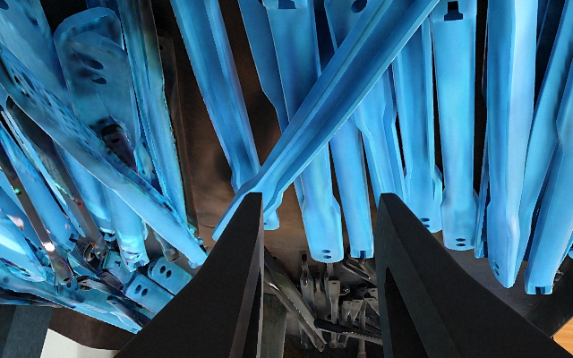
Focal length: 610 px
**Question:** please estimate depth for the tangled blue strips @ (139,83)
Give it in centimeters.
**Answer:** 13.0

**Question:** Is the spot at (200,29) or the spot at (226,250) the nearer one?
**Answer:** spot at (226,250)

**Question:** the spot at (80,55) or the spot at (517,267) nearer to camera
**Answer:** spot at (80,55)

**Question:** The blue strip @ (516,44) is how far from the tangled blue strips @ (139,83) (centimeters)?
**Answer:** 7.5

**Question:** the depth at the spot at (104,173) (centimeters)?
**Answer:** 12.4

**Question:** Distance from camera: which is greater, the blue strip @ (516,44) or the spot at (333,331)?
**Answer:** spot at (333,331)

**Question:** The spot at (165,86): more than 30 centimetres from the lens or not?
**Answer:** no

